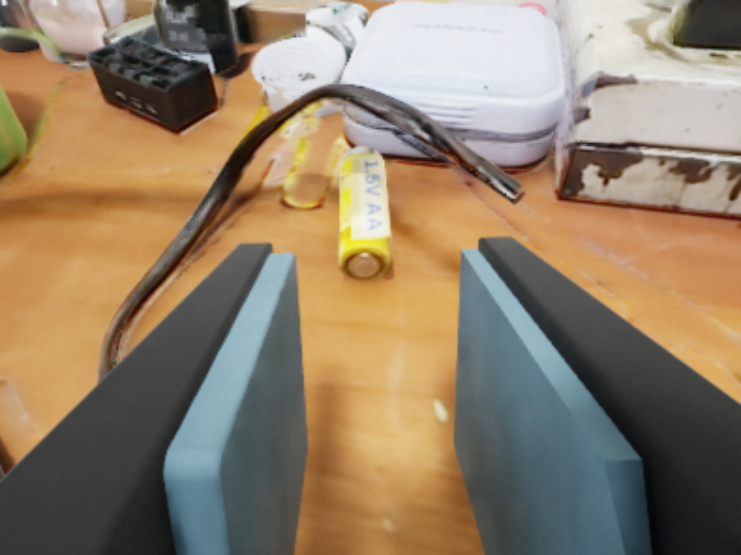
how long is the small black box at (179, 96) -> 0.054 meters.
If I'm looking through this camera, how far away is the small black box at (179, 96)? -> 0.186 meters.
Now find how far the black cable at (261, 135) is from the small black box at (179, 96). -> 0.058 meters.
